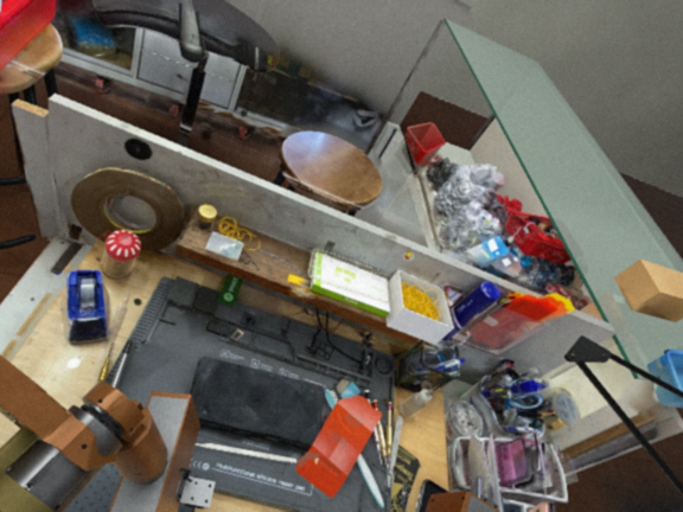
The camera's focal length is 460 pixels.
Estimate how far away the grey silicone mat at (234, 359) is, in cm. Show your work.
True span ≈ 45.7 cm
Edge pixels: (130, 334), (393, 397)
Span in pixels = √((393 - 130)² + (397 - 334)²) = 270 px
Distance from the camera = focal length · true span / span in pixels = 460 · 45.7 / 270 = 77.9 cm
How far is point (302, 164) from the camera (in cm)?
133.0
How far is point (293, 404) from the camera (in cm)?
72.9
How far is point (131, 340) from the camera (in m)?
0.691
